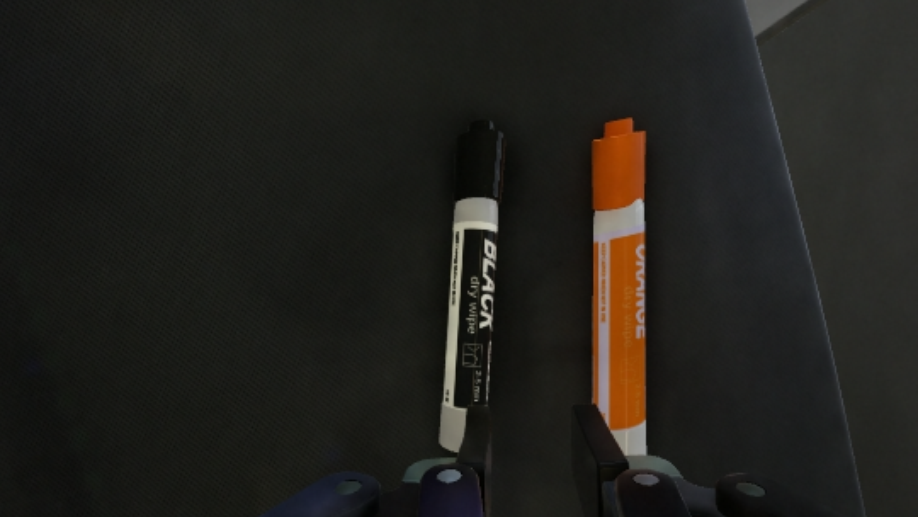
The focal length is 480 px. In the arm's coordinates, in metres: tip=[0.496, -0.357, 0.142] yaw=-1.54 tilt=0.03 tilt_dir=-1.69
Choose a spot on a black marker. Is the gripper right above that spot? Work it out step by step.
Black marker: pixel (480, 274)
Going straight down, the gripper lands at: (518, 383)
Gap right in the picture ≈ -0.016 m
Gap up in the picture ≈ 0.047 m
Picture right, in the arm's axes = (cos(yaw), sin(yaw)) = (cos(-1.54), sin(-1.54)) = (0.031, -1.000)
Picture up, in the arm's axes = (-sin(yaw), cos(yaw)) = (1.000, 0.031)
Move = gap right × picture right + gap up × picture up = -0.016 × (0.031, -1.000) + 0.047 × (1.000, 0.031) = (0.047, 0.017) m
Target = tip + move = (0.496, -0.357) + (0.047, 0.017) = (0.543, -0.340) m
Distance to move = √(0.047² + 0.017²) = 0.050 m
Lined up (within 0.02 m)? 0.050 ≥ 0.02, so no
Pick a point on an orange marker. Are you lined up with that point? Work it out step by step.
Orange marker: pixel (612, 289)
Going straight down, the gripper lands at: (518, 383)
Gap right in the picture ≈ 0.033 m
Gap up in the picture ≈ 0.040 m
Picture right, in the arm's axes = (cos(yaw), sin(yaw)) = (cos(-1.54), sin(-1.54)) = (0.031, -1.000)
Picture up, in the arm's axes = (-sin(yaw), cos(yaw)) = (1.000, 0.031)
Move = gap right × picture right + gap up × picture up = 0.033 × (0.031, -1.000) + 0.040 × (1.000, 0.031) = (0.041, -0.032) m
Target = tip + move = (0.496, -0.357) + (0.041, -0.032) = (0.537, -0.389) m
Distance to move = √(0.041² + (-0.032)²) = 0.052 m
Lined up (within 0.02 m)? 0.052 ≥ 0.02, so no
